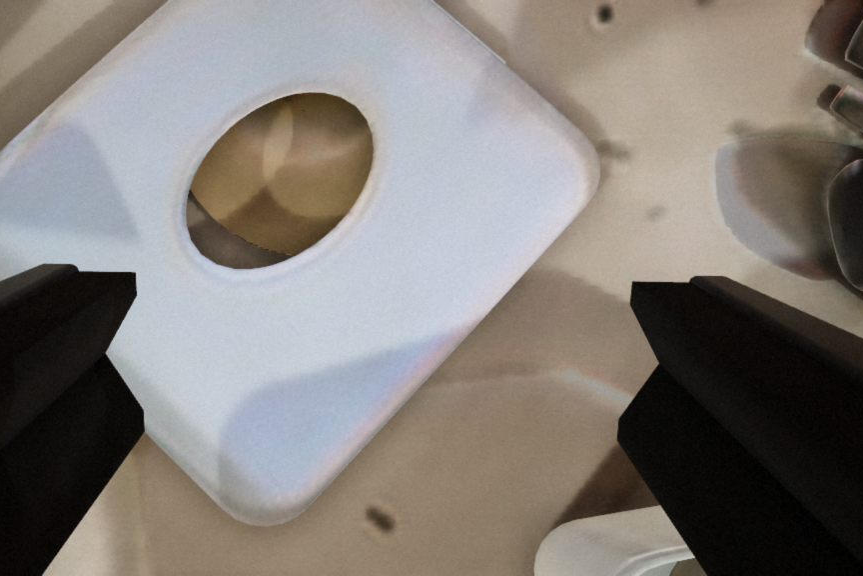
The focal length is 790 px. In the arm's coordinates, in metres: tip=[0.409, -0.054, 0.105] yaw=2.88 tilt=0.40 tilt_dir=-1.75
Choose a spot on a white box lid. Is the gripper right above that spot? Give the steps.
White box lid: pixel (110, 145)
Going straight down, the gripper lands at: (392, 371)
Error right in the picture ≈ -0.071 m
Error up in the picture ≈ 0.054 m
Picture right, in the arm's axes = (cos(yaw), sin(yaw)) = (cos(2.88), sin(2.88)) = (-0.966, 0.259)
Picture up, in the arm's axes = (-sin(yaw), cos(yaw)) = (-0.259, -0.966)
Move = error right · picture right + error up · picture up = -0.071 · (-0.966, 0.259) + 0.054 · (-0.259, -0.966) = (0.055, -0.071) m
Target = tip + move = (0.409, -0.054) + (0.055, -0.071) = (0.464, -0.125) m
Length of the move = √(0.055² + (-0.071)²) = 0.090 m
Lined up (within 0.02 m)? 0.090 ≥ 0.02, so no
